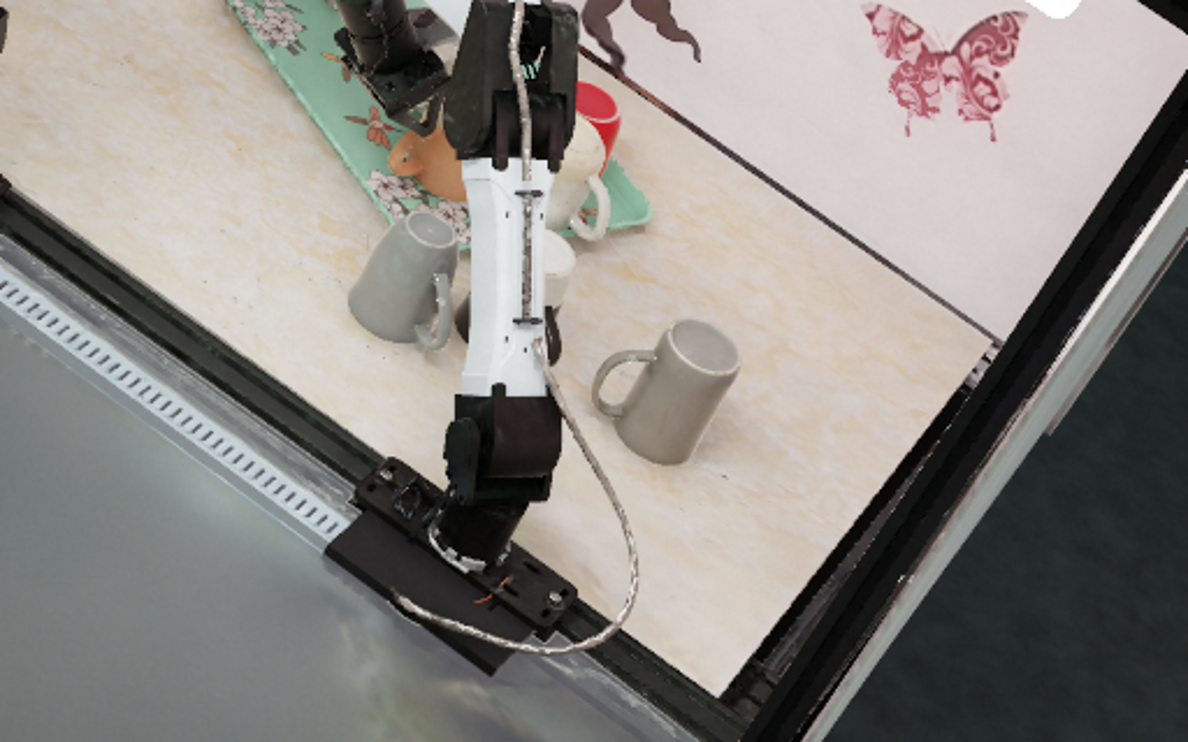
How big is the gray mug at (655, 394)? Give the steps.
Real size ≈ 13.2 cm
Edges: (626, 446), (698, 319)
Size in the image = √((698 − 626)² + (446 − 319)²) = 146 px
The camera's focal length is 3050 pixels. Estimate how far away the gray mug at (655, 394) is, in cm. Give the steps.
Depth = focal length × real size ÷ size in the image = 3050 × 13.2 ÷ 146 = 275.8 cm
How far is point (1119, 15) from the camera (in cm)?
297.4
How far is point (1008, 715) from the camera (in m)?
3.914
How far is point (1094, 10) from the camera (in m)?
2.985
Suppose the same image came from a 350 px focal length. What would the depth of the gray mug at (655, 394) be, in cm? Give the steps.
Depth = focal length × real size ÷ size in the image = 350 × 13.2 ÷ 146 = 31.6 cm
